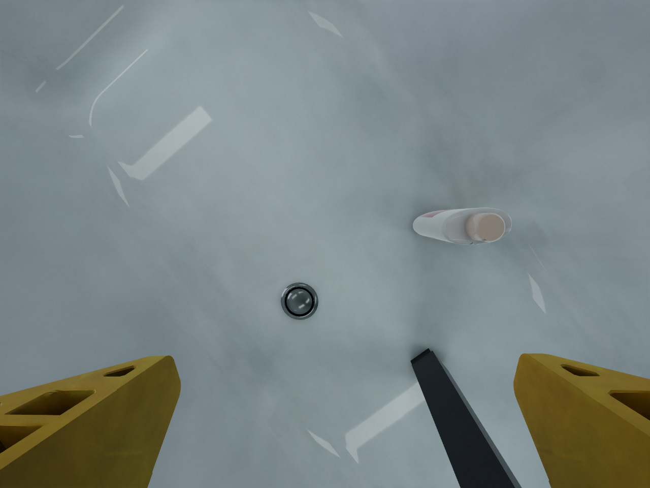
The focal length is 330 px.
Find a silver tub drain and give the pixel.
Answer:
(295, 300)

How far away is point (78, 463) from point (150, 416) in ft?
0.071

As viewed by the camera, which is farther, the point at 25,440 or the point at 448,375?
the point at 448,375

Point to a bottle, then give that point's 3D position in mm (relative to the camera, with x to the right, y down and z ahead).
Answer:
(454, 225), at (141, -20, 363)

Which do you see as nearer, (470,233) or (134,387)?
(134,387)

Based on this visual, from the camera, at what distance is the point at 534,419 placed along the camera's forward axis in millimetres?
83

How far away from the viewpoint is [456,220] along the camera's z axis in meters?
0.363

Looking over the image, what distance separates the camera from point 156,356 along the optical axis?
0.091m

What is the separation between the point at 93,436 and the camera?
67 mm

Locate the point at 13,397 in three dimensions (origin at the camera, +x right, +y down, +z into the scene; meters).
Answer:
(-0.066, 0.032, 0.071)

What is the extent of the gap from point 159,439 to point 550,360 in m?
0.102

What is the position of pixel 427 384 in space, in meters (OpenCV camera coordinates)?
(0.145, 0.198, 0.470)

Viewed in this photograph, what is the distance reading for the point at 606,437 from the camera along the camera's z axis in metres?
0.061

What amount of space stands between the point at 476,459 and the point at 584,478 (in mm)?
303

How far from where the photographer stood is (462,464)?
1.041ft

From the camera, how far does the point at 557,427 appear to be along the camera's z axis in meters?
0.074

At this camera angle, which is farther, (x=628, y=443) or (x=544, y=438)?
(x=544, y=438)

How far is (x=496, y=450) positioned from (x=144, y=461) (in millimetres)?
373

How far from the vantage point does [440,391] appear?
43.7 cm
